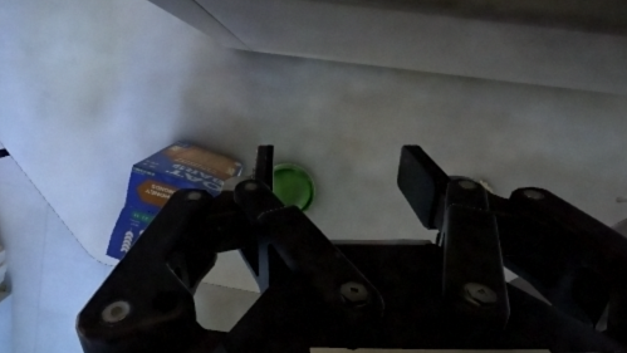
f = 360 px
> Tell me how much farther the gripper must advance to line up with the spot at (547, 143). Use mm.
247 mm
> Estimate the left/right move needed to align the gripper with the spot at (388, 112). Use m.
0.109 m right
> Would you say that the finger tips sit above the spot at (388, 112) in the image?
No
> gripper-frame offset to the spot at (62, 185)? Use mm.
305 mm left, 156 mm down, 252 mm forward
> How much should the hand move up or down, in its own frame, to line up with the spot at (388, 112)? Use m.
0.058 m down
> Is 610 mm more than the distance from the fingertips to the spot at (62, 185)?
Yes
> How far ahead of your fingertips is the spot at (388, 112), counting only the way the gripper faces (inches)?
10.3 in
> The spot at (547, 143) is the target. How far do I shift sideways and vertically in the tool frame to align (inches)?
11.8 in right, 3.7 in down
